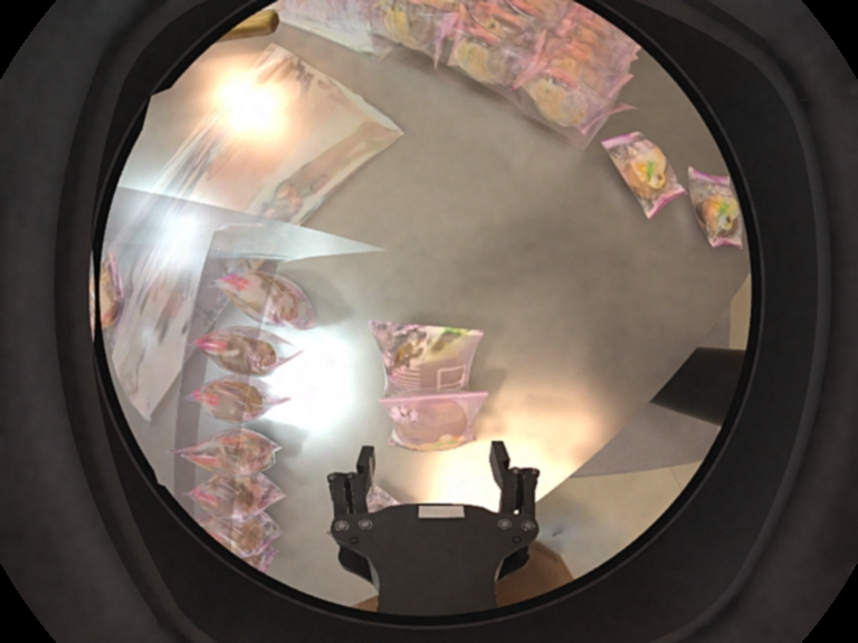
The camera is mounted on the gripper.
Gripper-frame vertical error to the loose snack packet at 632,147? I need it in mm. 221 up
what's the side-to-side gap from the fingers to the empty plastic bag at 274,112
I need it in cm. 15.5 to the left
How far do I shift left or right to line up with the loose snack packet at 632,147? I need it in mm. 196 to the right
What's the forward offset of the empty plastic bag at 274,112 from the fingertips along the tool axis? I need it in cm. 15.2
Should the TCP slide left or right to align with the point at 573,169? right
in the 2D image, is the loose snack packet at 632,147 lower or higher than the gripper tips higher
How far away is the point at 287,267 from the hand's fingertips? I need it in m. 0.201
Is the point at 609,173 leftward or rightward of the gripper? right
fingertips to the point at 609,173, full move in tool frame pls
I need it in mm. 179 to the right, 195 up, 148 forward
